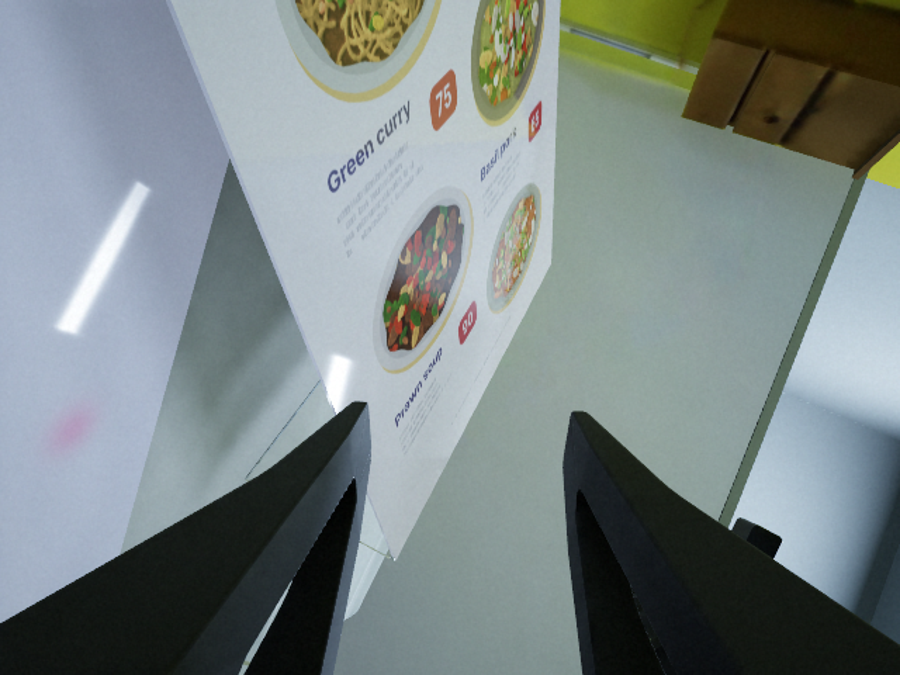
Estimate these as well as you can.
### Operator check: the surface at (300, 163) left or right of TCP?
Left

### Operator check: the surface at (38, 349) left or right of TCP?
Left

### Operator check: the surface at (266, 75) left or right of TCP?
Left

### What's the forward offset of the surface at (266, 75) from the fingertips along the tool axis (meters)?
Around 0.037 meters

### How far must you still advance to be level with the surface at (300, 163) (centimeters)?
Around 4.4 centimeters

